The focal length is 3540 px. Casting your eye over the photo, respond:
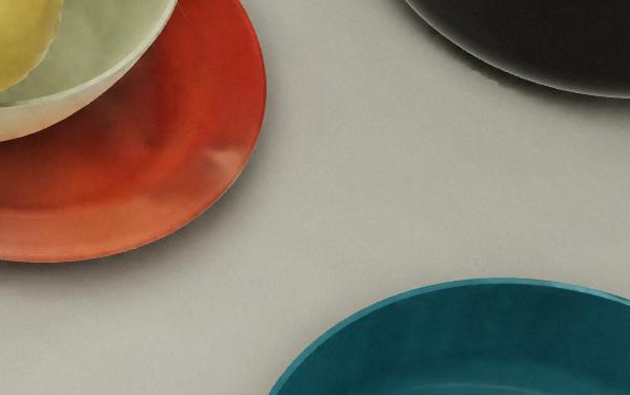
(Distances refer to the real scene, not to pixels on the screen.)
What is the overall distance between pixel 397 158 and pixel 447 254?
0.99 inches

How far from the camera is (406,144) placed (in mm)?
711

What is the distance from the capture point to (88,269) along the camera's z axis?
677 mm

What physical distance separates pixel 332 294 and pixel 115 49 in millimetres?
63

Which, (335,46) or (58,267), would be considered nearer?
(58,267)

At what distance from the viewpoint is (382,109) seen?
716 millimetres

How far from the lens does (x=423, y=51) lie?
28.66 inches

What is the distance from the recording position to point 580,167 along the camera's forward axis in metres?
0.72

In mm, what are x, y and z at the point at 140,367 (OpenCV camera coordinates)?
(-33, 32, 665)

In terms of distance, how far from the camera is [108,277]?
0.68 m

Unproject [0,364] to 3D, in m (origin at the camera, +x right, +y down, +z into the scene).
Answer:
(-0.059, 0.031, 0.659)

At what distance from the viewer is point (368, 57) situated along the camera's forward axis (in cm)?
72.4

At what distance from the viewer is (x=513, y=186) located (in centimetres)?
71.0

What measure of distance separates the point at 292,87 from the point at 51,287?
0.242 ft

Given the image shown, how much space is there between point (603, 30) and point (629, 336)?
2.73 inches

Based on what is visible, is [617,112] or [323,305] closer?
[323,305]

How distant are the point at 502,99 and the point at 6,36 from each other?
135 mm

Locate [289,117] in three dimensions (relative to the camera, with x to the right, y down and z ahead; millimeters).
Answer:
(-5, -16, 710)

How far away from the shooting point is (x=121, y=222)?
2.198ft

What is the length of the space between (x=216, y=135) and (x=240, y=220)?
1.8cm
